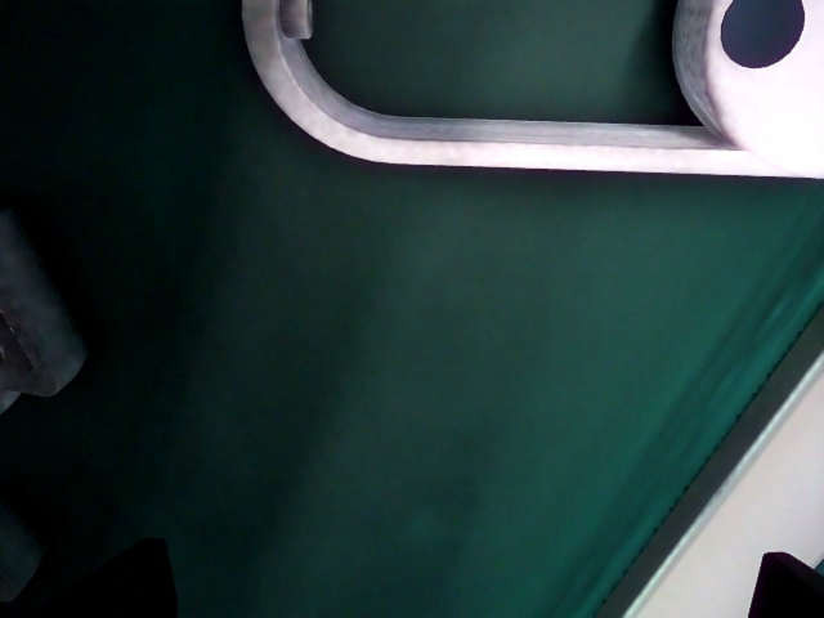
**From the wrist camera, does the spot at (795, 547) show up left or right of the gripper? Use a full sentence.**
Relative to the end effector, the spot at (795, 547) falls on the right.

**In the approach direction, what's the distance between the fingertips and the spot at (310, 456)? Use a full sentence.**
Counting only the direction the gripper points, the spot at (310, 456) is ahead of the jaw tips by 8.2 cm.

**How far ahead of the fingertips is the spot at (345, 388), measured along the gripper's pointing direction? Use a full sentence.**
The along-axis distance from the fingertips to the spot at (345, 388) works out to 8.2 cm.

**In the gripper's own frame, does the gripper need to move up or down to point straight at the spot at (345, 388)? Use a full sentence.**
In the gripper's frame, the vertical direction toward the spot at (345, 388) is down.

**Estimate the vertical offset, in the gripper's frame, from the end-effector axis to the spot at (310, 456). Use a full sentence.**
The gripper's vertical error to the spot at (310, 456), expressed in its own frame, is 4.1 cm down.

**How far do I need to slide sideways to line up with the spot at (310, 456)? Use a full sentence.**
Taken left-right from the claw, the spot at (310, 456) is located 3.8 cm to the left.

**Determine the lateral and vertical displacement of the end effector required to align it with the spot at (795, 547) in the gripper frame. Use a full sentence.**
The in-plane displacement from the gripper axis to the spot at (795, 547) amounts to 9.1 cm to the right and 6.0 cm down.

